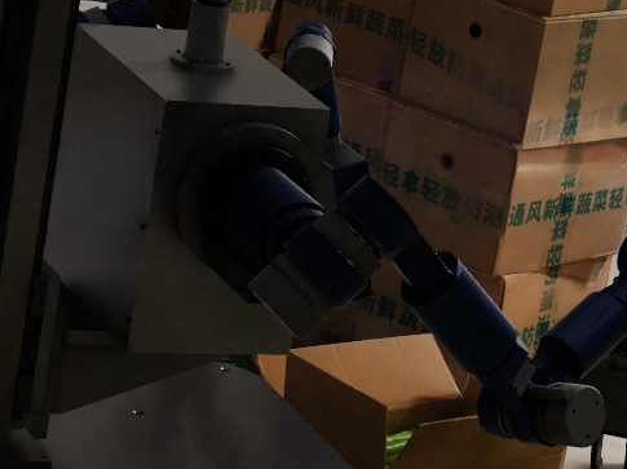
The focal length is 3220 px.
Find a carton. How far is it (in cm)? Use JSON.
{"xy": [515, 72], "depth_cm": 422.1}
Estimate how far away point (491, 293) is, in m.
4.31
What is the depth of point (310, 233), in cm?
301.5
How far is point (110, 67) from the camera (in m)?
3.30
